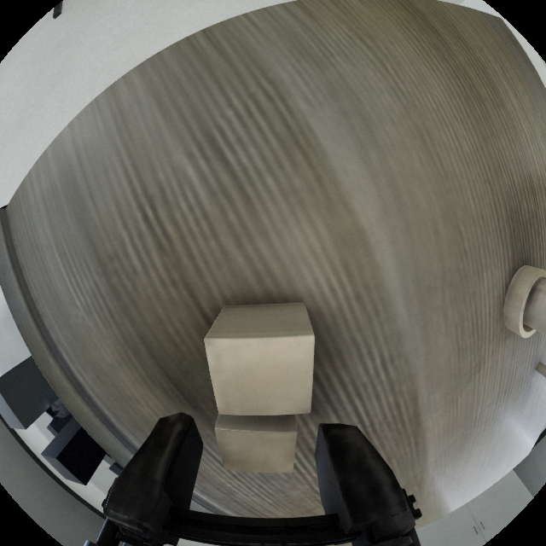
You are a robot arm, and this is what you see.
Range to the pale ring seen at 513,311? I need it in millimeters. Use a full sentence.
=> The pale ring seen at 513,311 has a depth from the camera of 80 mm.
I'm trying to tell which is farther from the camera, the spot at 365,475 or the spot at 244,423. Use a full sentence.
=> Between the spot at 365,475 and the spot at 244,423, the more distant from the lens is the spot at 244,423.
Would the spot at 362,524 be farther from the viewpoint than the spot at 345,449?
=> No.
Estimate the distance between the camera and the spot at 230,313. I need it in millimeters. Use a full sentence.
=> The spot at 230,313 sits 80 mm from the camera.
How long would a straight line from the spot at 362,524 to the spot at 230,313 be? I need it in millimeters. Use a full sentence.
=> The distance from the spot at 362,524 to the spot at 230,313 is 79 mm.
